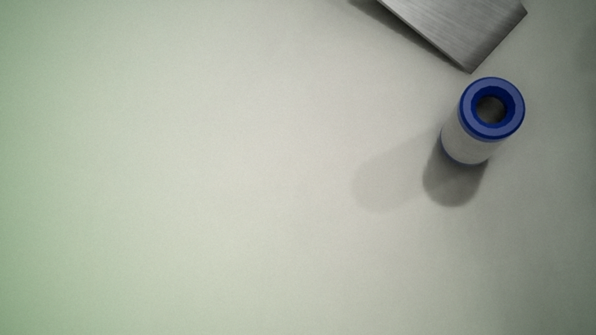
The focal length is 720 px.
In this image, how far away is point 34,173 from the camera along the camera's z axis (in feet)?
1.137

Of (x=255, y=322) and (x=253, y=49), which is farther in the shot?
(x=253, y=49)

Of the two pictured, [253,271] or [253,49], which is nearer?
[253,271]

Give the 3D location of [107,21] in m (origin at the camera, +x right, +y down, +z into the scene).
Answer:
(-0.095, -0.073, 0.360)

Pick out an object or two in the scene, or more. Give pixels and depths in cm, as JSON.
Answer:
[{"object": "idler", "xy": [482, 102], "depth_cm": 30.2}]

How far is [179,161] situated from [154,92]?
37mm

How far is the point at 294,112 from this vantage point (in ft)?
1.139

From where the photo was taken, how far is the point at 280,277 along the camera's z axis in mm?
332

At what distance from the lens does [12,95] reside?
1.164ft

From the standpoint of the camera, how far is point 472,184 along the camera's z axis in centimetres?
33.7

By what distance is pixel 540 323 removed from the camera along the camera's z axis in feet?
1.060

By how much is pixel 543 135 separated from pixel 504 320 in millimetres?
88

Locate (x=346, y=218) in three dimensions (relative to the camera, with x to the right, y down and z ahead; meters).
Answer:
(0.023, 0.024, 0.336)

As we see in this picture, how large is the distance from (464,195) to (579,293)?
6.7cm

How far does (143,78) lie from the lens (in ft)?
1.161

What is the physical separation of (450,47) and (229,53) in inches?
4.22

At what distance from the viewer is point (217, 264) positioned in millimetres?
334
